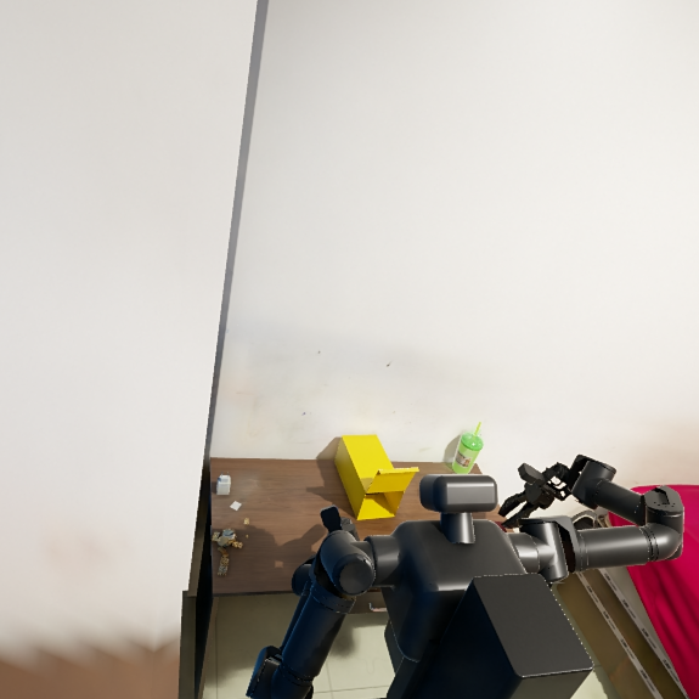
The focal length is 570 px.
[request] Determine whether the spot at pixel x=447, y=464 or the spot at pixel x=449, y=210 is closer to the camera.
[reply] The spot at pixel x=449, y=210
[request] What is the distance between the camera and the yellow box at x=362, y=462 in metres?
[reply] Approx. 1.87 metres
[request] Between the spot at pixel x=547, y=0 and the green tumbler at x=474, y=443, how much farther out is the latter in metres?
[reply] Approx. 0.67 metres
